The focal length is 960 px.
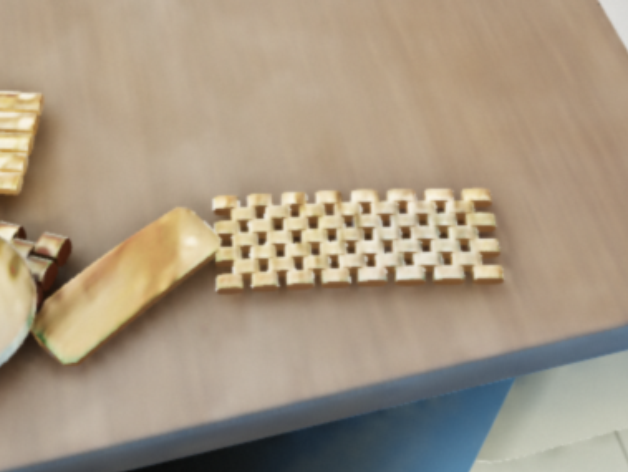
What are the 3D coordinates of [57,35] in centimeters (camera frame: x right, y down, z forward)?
(-6.1, -4.8, 22.9)

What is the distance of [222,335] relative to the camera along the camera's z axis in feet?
0.615

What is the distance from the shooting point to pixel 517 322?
0.191 metres

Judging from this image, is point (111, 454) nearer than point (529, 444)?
Yes

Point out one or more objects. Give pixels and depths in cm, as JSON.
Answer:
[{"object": "gold rectangular bar", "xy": [77, 308], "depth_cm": 18.5}]

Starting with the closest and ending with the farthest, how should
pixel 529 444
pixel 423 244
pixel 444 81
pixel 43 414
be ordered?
pixel 43 414 → pixel 423 244 → pixel 444 81 → pixel 529 444

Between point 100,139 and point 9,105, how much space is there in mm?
21

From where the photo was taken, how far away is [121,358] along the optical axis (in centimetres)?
18.4

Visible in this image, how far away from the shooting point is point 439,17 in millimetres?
237

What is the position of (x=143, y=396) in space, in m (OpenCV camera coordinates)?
(-0.032, 0.030, 0.180)

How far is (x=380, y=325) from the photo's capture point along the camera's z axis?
0.190 m

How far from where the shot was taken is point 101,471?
0.184 meters

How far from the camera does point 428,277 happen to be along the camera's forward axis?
0.643 feet

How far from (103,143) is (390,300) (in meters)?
0.073

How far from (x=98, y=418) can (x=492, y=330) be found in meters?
0.078

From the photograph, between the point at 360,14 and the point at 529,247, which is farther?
the point at 360,14

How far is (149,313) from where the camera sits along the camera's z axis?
0.621ft

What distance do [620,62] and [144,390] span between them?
0.138m
